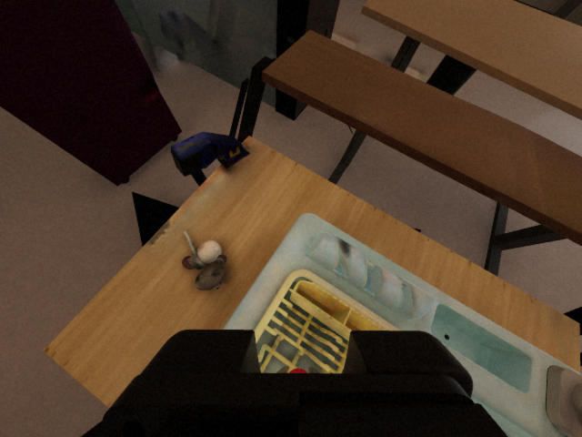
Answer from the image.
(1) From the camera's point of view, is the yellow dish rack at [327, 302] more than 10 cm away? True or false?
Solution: True.
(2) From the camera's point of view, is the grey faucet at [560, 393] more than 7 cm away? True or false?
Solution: True.
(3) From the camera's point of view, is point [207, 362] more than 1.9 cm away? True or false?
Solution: True.
